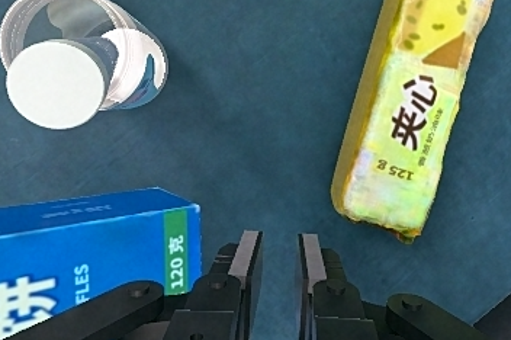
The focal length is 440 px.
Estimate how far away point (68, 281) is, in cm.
17.1
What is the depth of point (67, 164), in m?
0.30
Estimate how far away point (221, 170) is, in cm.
31.8
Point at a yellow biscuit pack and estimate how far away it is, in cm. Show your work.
Location: (394, 119)
Opposite edges: (362, 69), (459, 98)
Apparent size = sqrt((459 - 362)^2 + (98 - 69)^2) = 101 px
Real size ≈ 6.9 cm
Distance = focal length * real size / apparent size = 440 * 6.9 / 101 = 30.1 cm
